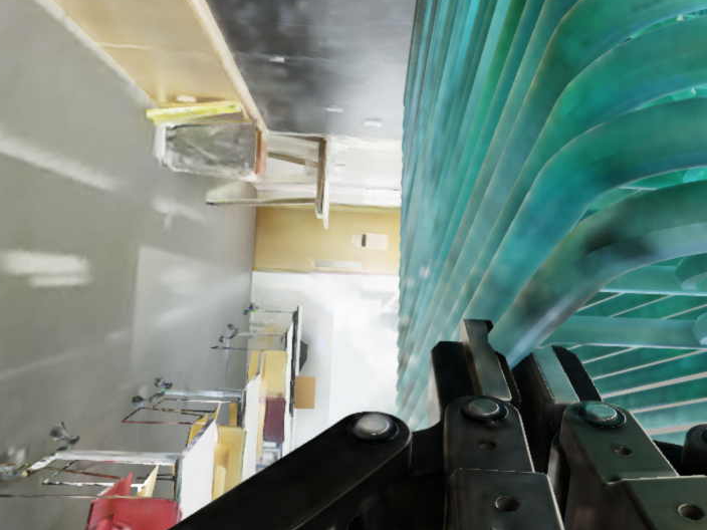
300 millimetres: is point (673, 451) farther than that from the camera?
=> No.
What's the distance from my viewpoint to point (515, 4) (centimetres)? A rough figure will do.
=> Point (515, 4) sits about 14 centimetres away.
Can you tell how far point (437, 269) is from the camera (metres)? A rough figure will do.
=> Estimated at 0.26 metres.
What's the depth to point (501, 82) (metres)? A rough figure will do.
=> Roughly 0.15 metres from the viewpoint.
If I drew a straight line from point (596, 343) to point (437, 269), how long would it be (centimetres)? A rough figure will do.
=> 12 centimetres or so.
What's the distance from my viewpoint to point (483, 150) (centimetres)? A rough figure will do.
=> Roughly 17 centimetres.
